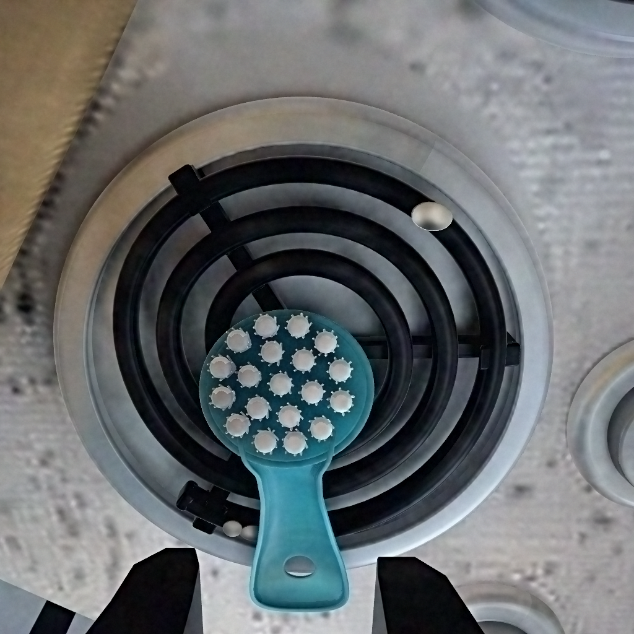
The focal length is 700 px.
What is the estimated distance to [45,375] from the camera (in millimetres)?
198

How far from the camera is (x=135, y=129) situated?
0.586ft

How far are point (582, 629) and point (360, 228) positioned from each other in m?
0.153

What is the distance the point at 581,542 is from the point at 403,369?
0.292 ft

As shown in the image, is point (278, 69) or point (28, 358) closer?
point (278, 69)

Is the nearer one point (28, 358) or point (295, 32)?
point (295, 32)

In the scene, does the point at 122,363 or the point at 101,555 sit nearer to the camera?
the point at 122,363

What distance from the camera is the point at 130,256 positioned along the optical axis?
16.9cm

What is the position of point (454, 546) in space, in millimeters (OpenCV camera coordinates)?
(42, 70, 215)

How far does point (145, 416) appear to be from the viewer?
0.181m

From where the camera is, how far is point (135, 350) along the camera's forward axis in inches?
6.96

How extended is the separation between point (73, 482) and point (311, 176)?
0.116m

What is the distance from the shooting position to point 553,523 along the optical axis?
21.3cm

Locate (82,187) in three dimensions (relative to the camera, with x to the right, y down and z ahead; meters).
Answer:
(-0.061, -0.034, 0.183)

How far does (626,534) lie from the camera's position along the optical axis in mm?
214

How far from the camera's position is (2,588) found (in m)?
0.930

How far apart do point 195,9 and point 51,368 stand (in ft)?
0.338
